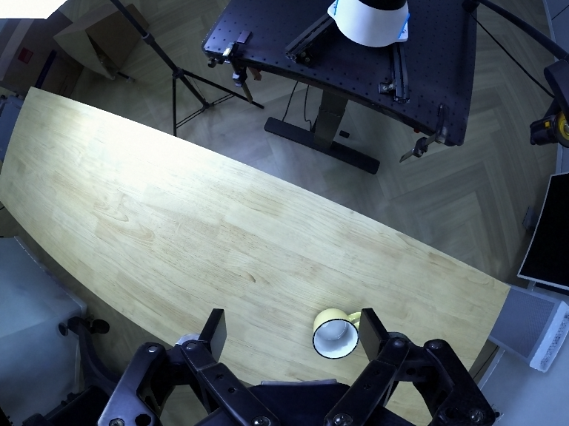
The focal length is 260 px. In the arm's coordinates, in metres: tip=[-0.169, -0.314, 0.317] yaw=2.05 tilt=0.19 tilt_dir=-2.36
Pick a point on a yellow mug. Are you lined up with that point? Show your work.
Yellow mug: at (329, 345)
Where the gripper would land: (297, 246)
Offset right in the image ~ 0.073 m
Offset up in the image ~ -0.225 m
Image right, in the arm's axes = (cos(yaw), sin(yaw)) = (cos(2.05), sin(2.05)) = (-0.461, 0.887)
Image up, in the arm's axes = (-sin(yaw), cos(yaw)) = (-0.887, -0.461)
Move = offset right * image right + offset up * image up = 0.073 * (-0.461, 0.887) + (-0.225) * (-0.887, -0.461) = (0.166, 0.168) m
New position = tip + move = (-0.169, -0.314) + (0.166, 0.168) = (-0.003, -0.146) m
Distance to move = sqrt(0.166**2 + 0.168**2) = 0.236 m
Lined up (within 0.02 m)? 0.236 >= 0.02, so no
